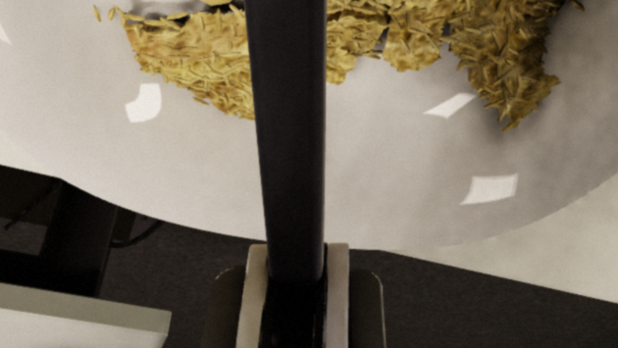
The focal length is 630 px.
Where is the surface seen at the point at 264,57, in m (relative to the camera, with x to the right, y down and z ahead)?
(-0.007, -0.018, 0.097)

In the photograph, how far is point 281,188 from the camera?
0.112 metres

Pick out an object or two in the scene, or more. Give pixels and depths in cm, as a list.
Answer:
- rice (415,34): 19.3 cm

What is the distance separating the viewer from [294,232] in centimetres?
11.8

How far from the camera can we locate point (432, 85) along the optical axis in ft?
0.733

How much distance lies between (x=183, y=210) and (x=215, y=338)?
0.117m

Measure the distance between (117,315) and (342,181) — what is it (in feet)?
0.665

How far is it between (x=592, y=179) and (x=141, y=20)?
15.4cm

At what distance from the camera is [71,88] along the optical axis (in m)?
0.197

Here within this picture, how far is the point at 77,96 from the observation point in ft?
0.655

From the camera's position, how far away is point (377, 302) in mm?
127

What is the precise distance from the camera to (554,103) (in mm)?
203

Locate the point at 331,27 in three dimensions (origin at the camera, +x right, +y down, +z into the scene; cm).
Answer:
(0.7, -4.5, 19.2)

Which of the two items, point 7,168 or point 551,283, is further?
point 7,168

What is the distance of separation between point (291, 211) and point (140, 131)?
117mm

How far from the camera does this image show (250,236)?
0.802ft

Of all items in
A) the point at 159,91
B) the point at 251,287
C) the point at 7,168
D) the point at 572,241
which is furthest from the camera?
the point at 7,168

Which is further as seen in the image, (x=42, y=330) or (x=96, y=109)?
(x=42, y=330)
